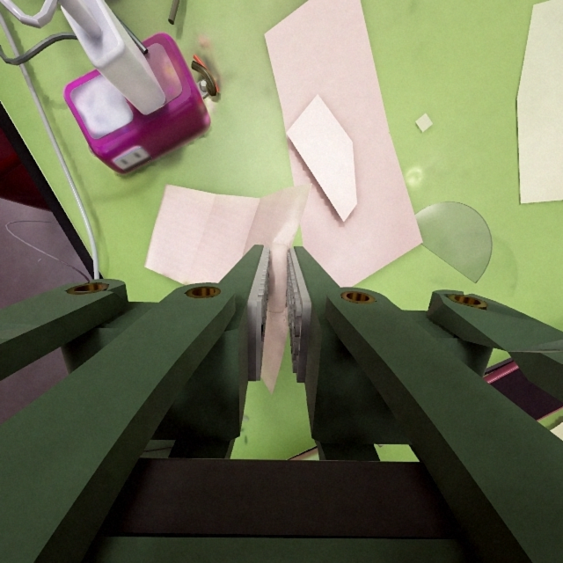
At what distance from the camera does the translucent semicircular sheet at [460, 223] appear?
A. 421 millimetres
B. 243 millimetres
B
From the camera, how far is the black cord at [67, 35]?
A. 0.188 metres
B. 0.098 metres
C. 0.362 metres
A
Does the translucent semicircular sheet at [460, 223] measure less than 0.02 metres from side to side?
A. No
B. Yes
A
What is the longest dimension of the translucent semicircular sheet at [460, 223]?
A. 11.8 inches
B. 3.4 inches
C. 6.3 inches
B
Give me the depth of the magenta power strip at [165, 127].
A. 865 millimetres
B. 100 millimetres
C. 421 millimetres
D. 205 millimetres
D
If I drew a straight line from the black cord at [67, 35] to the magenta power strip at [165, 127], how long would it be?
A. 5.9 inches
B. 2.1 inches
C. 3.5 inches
C
